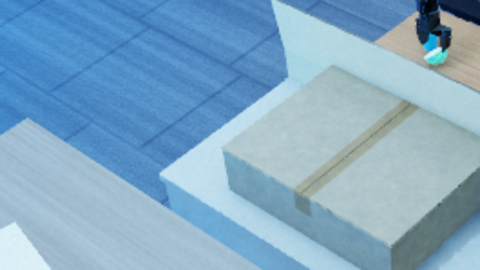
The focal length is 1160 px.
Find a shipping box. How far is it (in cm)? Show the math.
Pixel: (336, 169)
Edge pixels: (268, 110), (461, 226)
Size in the image = sqrt((461 - 268)^2 + (226 - 110)^2) = 225 px
Actual size: about 52.5 cm
Distance = focal length * actual size / size in the image = 1160 * 52.5 / 225 = 270.7 cm
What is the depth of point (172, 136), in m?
3.913
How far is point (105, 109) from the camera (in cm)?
406.2
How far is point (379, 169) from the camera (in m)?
2.517
